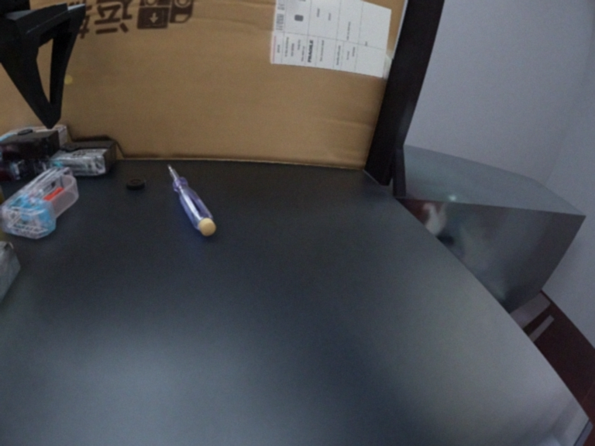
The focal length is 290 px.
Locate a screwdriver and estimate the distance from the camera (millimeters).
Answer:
[197, 216], 198 millimeters

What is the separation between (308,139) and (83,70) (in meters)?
0.291

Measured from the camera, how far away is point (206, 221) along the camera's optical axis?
0.196 m

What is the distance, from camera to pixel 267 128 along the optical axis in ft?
1.093

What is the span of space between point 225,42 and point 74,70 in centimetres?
17.5

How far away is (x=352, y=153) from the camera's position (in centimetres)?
38.8

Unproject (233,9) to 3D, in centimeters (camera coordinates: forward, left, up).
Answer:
(24.3, 6.9, 23.0)

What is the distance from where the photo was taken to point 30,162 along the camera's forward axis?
212 millimetres

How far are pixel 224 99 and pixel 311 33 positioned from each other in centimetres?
12.8

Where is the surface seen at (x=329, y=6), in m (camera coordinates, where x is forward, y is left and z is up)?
(0.267, -0.038, 0.254)

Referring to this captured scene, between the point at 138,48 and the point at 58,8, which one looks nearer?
the point at 58,8

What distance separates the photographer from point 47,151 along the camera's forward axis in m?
0.205

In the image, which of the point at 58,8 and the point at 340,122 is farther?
the point at 340,122

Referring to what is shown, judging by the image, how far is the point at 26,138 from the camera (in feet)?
0.617

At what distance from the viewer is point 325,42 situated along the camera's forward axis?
292 millimetres

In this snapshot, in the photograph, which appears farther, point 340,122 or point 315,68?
point 340,122

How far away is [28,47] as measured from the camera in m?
0.072

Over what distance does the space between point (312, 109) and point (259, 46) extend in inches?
4.08
